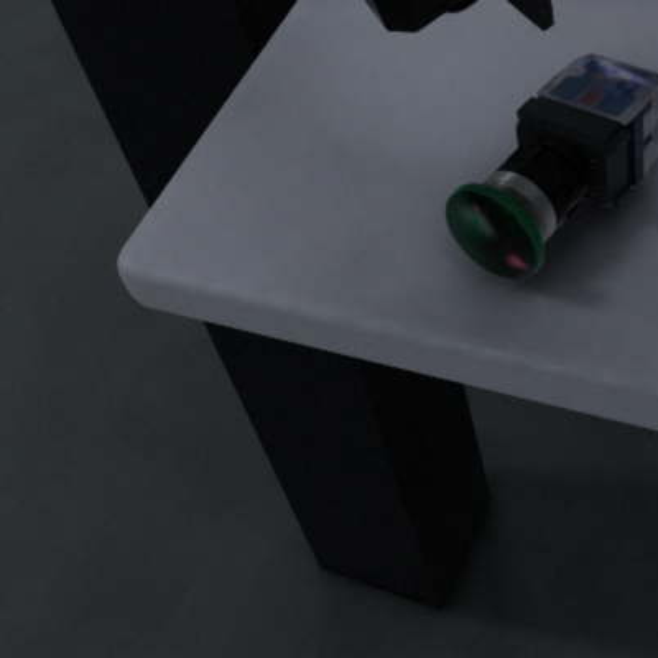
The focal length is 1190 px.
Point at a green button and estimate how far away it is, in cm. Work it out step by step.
Location: (593, 152)
Edges: (477, 264), (644, 69)
Apparent size = √((644 - 477)² + (264 - 69)²) = 257 px
True size ≈ 9.0 cm
Depth = focal length × true size / apparent size = 1190 × 9.0 / 257 = 41.7 cm
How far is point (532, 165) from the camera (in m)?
0.400
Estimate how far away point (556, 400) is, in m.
0.400
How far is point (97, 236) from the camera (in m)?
1.737
